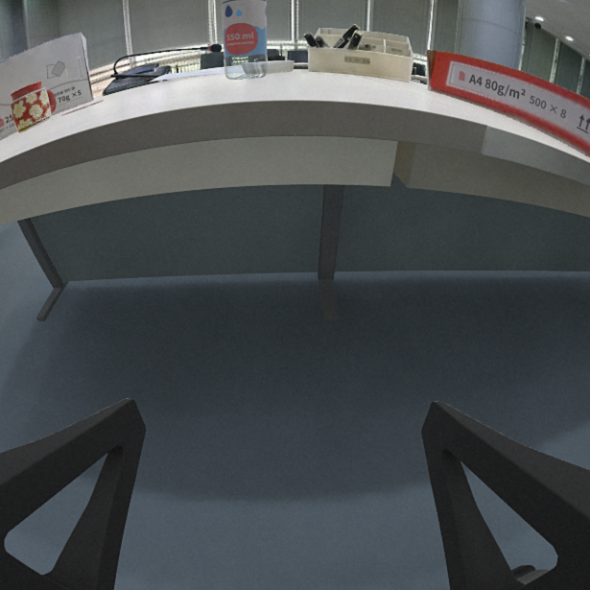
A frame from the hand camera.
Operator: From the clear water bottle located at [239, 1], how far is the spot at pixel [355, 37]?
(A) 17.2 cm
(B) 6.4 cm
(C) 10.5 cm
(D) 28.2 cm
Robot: D
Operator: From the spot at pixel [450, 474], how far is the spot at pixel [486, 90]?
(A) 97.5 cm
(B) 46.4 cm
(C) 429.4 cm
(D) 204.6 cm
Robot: B
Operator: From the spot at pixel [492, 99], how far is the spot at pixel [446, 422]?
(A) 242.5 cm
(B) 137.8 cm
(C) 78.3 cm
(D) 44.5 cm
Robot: D
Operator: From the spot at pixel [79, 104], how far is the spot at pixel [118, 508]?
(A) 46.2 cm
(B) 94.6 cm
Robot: B
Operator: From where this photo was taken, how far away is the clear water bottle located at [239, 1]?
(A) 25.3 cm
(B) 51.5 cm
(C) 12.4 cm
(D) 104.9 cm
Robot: A
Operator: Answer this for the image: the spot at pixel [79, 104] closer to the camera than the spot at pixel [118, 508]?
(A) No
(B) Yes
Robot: A
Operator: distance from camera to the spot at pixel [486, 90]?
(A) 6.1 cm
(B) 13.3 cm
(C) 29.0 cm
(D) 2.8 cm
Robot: C
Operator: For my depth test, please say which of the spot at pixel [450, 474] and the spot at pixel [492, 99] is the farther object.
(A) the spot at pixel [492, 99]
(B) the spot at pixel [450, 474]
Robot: A
